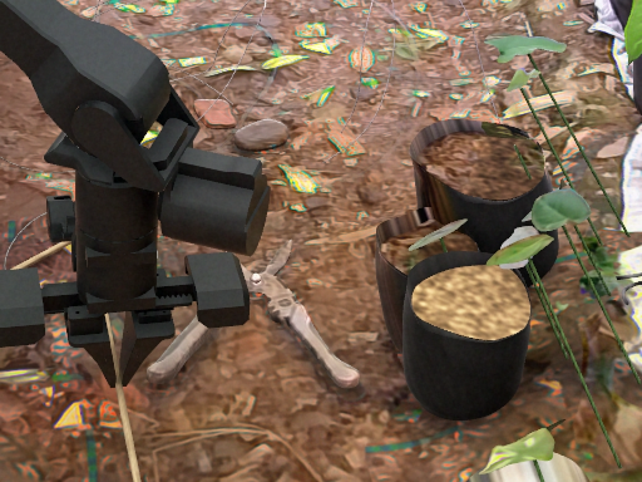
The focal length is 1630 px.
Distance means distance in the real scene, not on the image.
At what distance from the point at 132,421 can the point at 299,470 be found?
138mm

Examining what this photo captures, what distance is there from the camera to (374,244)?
4.662 feet

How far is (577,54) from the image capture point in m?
1.631

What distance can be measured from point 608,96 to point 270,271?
0.405m

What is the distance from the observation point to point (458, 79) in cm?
164.6

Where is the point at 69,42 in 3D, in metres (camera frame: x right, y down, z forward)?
(-0.162, -0.128, 1.045)

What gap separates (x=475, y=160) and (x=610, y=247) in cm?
14.1

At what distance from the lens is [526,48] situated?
1.306 meters

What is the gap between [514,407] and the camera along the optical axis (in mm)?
1255

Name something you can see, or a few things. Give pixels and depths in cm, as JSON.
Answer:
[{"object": "pruning shears", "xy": [296, 319], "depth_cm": 133.7}, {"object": "stone", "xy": [265, 141], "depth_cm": 154.3}, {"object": "black pot", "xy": [452, 354], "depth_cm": 121.3}]

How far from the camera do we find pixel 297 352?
1.323m

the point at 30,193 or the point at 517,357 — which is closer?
the point at 517,357

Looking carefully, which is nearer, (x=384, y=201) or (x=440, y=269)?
(x=440, y=269)

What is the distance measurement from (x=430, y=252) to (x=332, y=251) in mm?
145

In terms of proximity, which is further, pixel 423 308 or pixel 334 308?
pixel 334 308

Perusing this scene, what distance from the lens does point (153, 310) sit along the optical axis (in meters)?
1.181

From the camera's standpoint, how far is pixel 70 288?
3.827 feet

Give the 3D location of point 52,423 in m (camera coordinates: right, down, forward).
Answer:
(-0.206, 0.140, 1.246)
